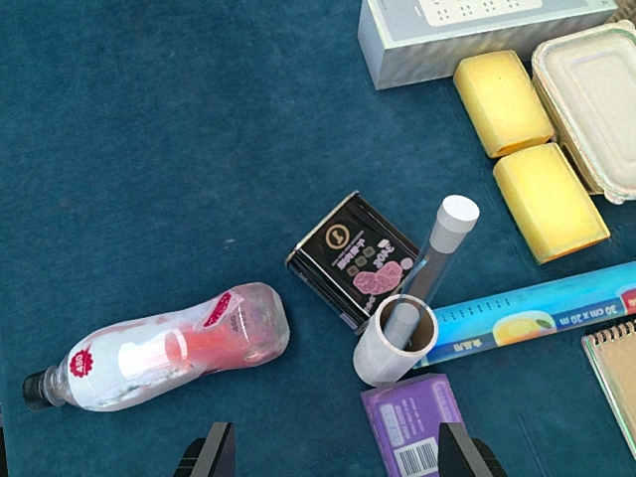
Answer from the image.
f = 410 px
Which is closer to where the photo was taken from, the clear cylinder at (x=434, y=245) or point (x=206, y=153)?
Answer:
The clear cylinder at (x=434, y=245).
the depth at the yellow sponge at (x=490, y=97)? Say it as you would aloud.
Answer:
Four hundred thirty millimetres.
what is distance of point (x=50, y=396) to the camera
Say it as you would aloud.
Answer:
Three hundred nineteen millimetres.
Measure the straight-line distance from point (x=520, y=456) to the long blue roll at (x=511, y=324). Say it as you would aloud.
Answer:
One hundred twenty millimetres.
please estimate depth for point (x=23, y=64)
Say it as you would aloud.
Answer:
Four hundred fifty-seven millimetres.
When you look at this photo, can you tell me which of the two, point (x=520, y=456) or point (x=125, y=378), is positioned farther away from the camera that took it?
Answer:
Point (x=520, y=456).
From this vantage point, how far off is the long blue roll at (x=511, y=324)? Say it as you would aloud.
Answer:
Three hundred fifty-one millimetres.
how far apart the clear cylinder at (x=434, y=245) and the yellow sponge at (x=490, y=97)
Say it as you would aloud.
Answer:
Two hundred seventy-two millimetres.
